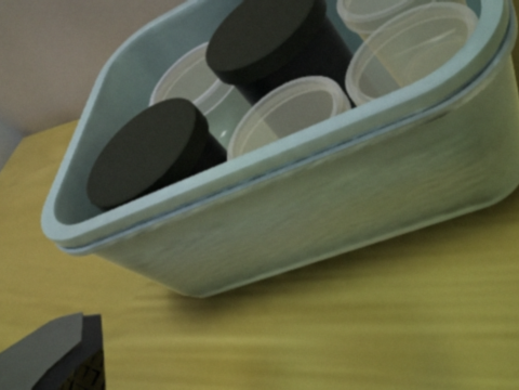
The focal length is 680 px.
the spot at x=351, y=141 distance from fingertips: 0.131 m
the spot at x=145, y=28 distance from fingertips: 0.312 m
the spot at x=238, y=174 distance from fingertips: 0.145 m
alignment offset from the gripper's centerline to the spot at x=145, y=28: left 0.096 m and up 0.049 m
